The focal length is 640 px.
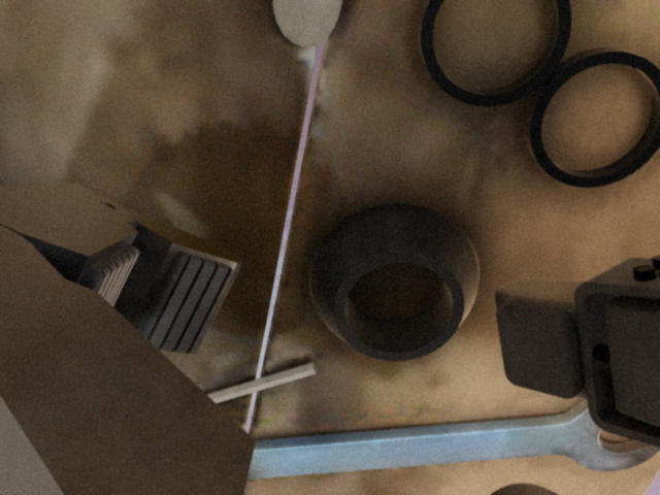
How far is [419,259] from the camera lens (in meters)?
0.166

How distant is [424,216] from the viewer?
6.78 inches

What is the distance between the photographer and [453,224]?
0.176 metres

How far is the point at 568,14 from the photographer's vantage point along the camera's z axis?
14.8 centimetres

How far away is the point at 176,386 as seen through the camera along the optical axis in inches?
2.30

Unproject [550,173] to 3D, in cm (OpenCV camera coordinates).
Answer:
(5.7, -1.9, 16.6)

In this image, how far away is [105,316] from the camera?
66 millimetres

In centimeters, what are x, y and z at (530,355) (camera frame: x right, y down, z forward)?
(4.3, 2.3, 13.8)

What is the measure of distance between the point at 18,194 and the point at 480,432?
163 millimetres

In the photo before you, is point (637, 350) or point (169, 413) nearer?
point (169, 413)

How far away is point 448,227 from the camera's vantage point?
0.569ft

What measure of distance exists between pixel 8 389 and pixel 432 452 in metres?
0.188

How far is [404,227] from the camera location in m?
0.169

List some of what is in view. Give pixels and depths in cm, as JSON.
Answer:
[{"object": "silver combination wrench", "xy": [574, 427], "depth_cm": 20.9}, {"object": "black headset cover", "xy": [369, 248], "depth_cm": 16.8}, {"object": "black spacer ring", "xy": [583, 180], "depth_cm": 16.7}]

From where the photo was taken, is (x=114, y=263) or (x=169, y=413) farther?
(x=114, y=263)

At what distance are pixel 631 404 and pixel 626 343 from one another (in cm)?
1.3

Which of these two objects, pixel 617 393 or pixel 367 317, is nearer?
pixel 617 393

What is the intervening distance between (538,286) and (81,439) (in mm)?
121
